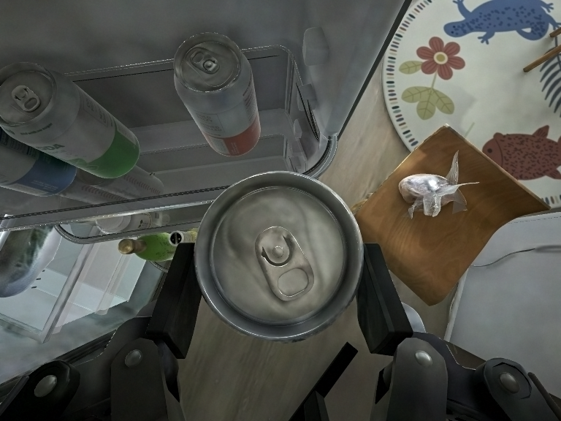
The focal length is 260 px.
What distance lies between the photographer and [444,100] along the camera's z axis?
150.2cm

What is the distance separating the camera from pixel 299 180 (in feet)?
0.30

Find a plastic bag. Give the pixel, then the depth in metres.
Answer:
(434, 196), 0.575 metres

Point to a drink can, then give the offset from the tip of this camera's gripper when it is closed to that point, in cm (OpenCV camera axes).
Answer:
(281,271), offset (0.1, 0.6, -2.9)

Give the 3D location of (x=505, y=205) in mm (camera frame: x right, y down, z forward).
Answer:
(658, -16, 772)

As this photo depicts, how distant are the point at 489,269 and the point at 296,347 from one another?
972 millimetres

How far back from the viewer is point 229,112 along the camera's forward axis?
0.727 feet

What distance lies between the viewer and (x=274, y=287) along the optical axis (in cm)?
8.5

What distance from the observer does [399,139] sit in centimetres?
147.2

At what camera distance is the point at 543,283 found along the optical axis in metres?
0.95

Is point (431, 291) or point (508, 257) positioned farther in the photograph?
point (508, 257)

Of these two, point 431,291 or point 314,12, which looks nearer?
point 314,12

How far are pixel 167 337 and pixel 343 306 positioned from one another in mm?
54

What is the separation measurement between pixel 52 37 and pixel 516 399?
32.6cm

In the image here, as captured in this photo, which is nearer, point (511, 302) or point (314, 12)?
point (314, 12)

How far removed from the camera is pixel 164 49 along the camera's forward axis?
23.2 centimetres

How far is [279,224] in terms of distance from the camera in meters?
0.09

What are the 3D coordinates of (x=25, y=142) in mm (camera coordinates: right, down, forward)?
(-205, -55, 212)

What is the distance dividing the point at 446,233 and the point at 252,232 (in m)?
0.88

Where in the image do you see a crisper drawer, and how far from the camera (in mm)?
(101, 276), 925 mm
